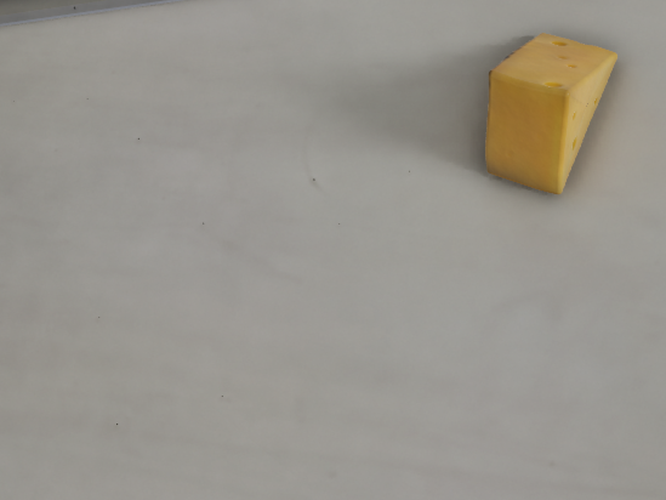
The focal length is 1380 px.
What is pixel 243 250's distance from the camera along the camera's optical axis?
57.6 centimetres

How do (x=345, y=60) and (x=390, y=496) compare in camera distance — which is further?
(x=345, y=60)

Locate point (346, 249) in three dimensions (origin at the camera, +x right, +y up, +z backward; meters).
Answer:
(0.005, 0.000, -0.566)

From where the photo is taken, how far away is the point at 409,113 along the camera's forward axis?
59.2cm

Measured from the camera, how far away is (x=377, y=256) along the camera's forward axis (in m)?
0.56

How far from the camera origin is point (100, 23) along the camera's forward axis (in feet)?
2.15

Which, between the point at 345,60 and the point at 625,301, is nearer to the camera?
the point at 625,301

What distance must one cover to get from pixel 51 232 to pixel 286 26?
14.3 cm

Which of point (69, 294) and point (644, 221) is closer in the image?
point (644, 221)

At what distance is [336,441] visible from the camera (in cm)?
52.7

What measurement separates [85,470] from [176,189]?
0.422 ft

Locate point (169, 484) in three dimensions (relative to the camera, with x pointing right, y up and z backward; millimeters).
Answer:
(-63, -90, -532)

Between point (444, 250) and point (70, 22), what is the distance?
0.23 m

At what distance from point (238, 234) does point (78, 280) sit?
0.07m

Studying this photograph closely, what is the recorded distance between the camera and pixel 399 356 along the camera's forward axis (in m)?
0.54

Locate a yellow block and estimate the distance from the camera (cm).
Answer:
(561,98), 52.4 cm

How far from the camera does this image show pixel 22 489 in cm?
54.4

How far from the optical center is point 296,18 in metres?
0.63
